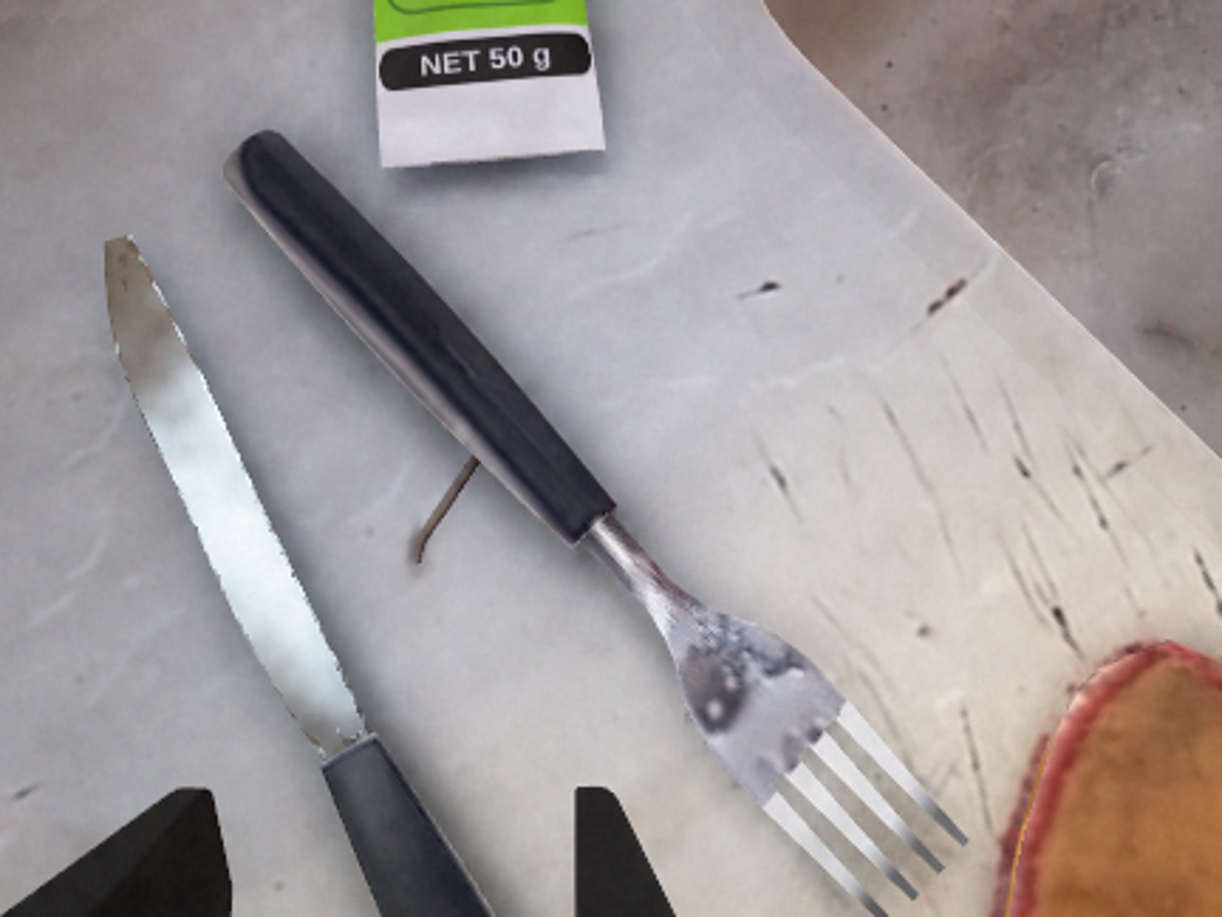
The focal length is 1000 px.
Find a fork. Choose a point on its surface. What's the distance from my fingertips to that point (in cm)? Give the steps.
Where the fingertips would meet: at (399, 839), depth ≈ 8.9 cm
Fork: at (779, 706), depth ≈ 15.5 cm
Forward = object depth − fingertip depth = 15.5 − 8.9 = 6.6 cm
Right of the fingertips ≈ 4.8 cm
Down from the fingertips ≈ 0.4 cm
Straight-line distance = √(forward² + right² + down²) = √(6.6² + 4.8² + 0.4²) = 8.2 cm
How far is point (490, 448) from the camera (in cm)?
15.5
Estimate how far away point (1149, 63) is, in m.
0.287
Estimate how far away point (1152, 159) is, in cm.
28.2
